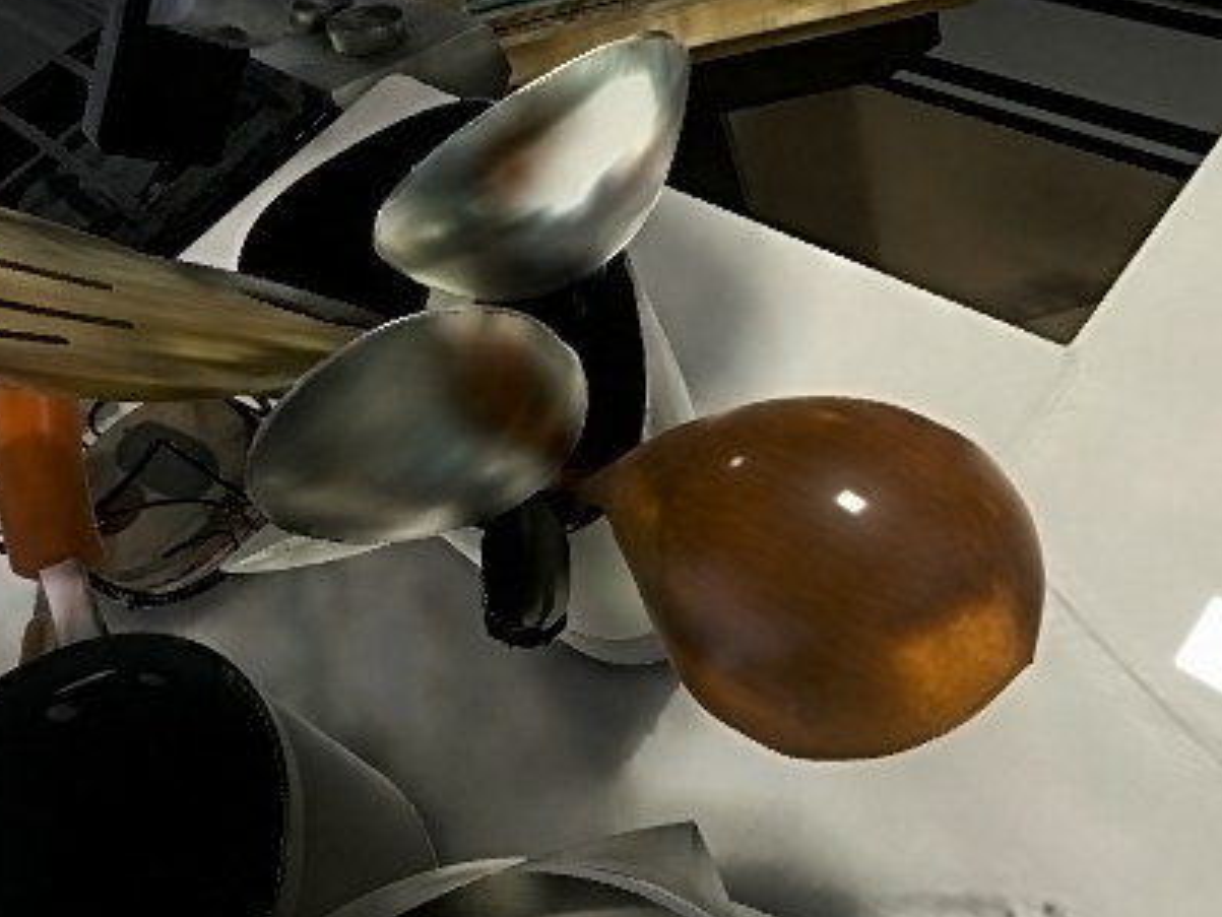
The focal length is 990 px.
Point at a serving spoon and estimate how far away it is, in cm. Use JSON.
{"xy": [449, 421], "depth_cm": 18.0}
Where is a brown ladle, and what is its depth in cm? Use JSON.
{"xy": [742, 552], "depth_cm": 18.0}
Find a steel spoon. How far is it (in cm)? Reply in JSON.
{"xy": [617, 105], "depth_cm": 18.4}
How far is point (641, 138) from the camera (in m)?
0.201
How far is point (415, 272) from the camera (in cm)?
20.7
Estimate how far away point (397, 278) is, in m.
0.428
